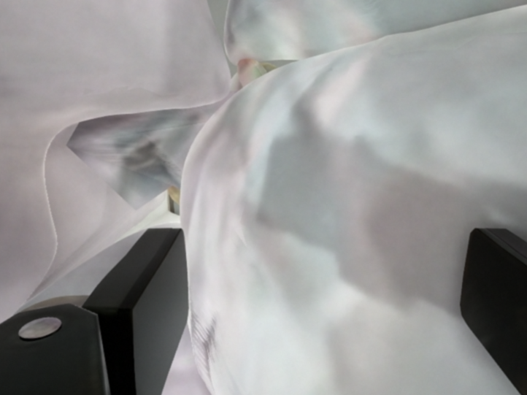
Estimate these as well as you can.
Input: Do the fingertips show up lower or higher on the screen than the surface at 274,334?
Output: Higher
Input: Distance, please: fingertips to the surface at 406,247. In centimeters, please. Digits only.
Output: 2.6
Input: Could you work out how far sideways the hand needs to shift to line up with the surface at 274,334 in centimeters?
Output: left 1.1
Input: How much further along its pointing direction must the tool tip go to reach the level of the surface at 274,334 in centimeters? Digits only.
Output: 2.7
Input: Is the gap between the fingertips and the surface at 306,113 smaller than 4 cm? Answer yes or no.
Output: No
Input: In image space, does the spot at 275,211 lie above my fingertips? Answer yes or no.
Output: Yes
